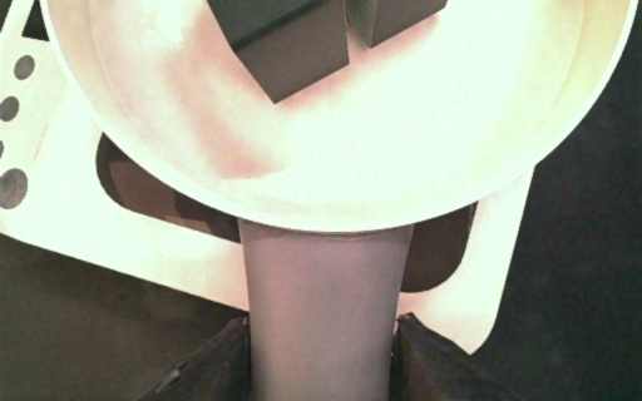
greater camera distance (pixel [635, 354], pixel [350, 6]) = Pixel [635, 354].
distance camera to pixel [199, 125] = 4 inches.
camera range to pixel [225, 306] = 6 inches.
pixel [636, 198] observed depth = 6 inches.
